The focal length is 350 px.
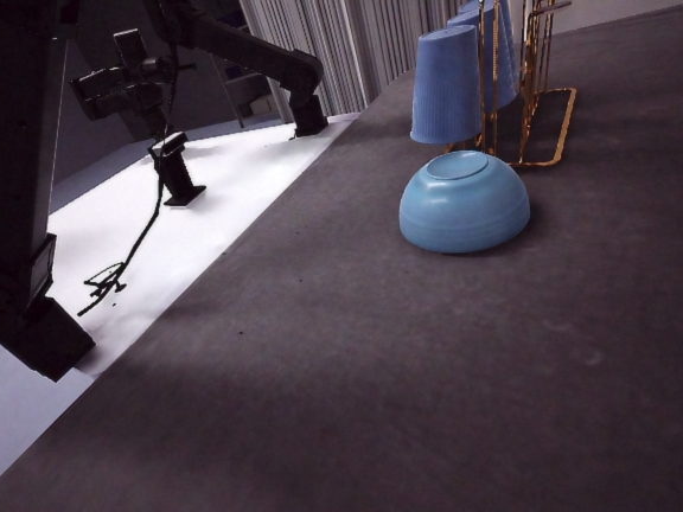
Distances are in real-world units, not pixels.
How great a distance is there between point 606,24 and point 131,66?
3.365 feet

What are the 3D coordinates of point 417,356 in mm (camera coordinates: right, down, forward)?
(53, 71, 259)

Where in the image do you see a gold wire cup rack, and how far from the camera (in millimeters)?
[537, 12], 341 millimeters

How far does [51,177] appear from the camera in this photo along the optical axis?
28.7 centimetres

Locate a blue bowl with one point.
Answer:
[440, 213]

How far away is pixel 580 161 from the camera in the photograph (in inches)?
15.69

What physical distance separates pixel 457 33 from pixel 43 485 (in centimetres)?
54.4

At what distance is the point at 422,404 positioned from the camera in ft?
0.755

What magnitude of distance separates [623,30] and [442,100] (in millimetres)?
546

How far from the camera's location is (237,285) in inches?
15.22

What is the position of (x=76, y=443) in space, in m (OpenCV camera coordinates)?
(-0.220, 0.156, 0.270)

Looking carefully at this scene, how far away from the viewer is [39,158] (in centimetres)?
25.1

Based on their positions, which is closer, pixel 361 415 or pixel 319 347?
pixel 361 415

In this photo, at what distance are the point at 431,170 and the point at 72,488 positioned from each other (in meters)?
0.394

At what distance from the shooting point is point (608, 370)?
22.2cm

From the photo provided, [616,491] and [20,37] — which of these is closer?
[616,491]

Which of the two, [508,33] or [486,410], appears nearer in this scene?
[486,410]

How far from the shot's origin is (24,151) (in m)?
0.238

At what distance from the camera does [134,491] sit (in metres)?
0.227
